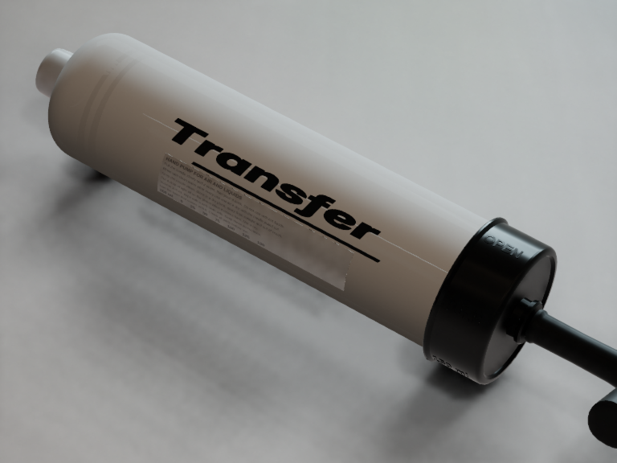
What's the camera's distance to the point at <444, 299>? Report lengths in cm.
Answer: 57.1
Can you tell me which is farther away, the point at <574, 24> or the point at <71, 178>?
Answer: point at <574, 24>
what is distance of the white air pump at <365, 233> to the camera
Report lengths in cm.
Answer: 58.0
